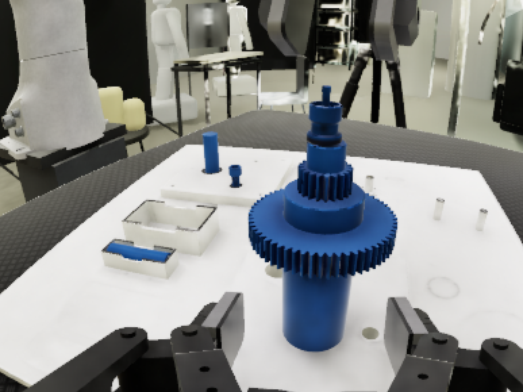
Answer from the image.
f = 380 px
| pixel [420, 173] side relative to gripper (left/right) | Right. |
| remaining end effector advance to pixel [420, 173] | 29 cm. |
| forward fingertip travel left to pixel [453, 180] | 28 cm. |
